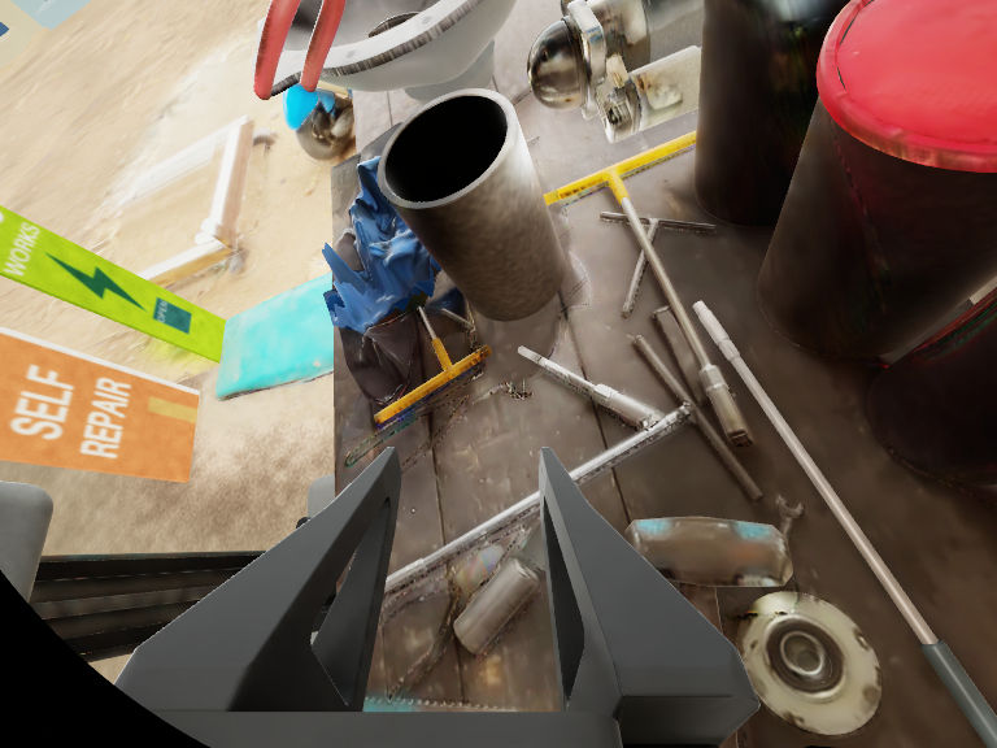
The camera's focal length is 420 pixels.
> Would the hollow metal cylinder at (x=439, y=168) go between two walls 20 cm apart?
Yes
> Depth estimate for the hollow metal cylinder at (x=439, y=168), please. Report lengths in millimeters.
About 311 mm
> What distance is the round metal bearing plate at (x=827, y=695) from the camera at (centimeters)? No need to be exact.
About 21 cm
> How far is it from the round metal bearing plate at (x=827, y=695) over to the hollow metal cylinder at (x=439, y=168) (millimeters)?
About 392 mm
